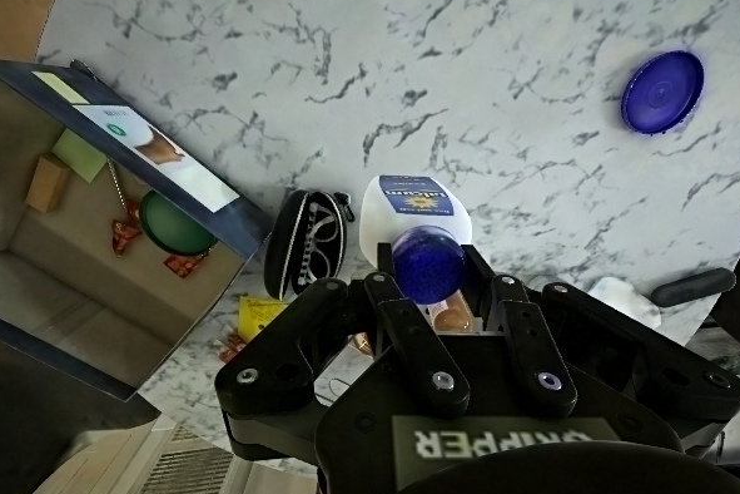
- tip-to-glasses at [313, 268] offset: 4.4 inches to the left, 5.5 inches down, 9.9 inches forward
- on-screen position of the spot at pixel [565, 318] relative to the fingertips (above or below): below
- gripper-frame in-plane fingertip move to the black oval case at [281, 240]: 5.2 inches to the left, 2.6 inches down
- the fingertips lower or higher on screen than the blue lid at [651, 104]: lower
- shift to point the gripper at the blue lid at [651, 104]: 12.2 inches to the right, 3.0 inches up
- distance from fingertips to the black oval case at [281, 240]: 9.4 inches
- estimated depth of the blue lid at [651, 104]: 14.8 inches
